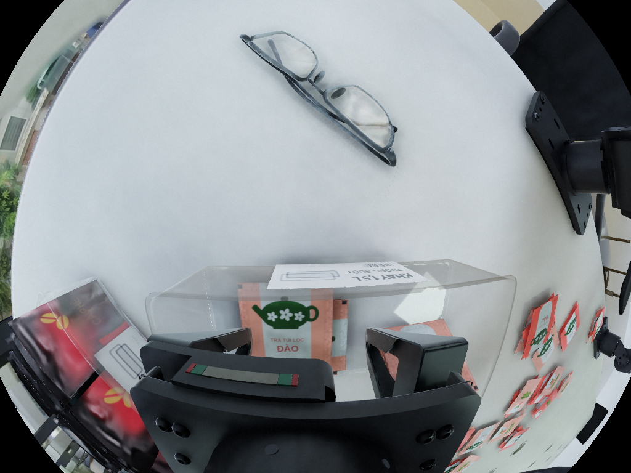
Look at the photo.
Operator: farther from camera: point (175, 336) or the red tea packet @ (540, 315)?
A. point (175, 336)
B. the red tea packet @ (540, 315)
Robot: B.
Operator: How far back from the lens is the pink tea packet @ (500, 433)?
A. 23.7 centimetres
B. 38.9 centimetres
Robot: A.
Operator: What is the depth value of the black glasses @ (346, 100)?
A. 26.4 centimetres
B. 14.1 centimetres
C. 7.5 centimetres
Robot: B.
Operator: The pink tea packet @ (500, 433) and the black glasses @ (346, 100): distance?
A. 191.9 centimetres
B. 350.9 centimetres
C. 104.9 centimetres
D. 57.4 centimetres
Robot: D.
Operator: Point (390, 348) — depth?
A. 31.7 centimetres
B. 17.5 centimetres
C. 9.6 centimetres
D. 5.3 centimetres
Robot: C.
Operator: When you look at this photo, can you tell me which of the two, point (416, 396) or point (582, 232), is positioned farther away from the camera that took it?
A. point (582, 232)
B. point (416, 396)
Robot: A.
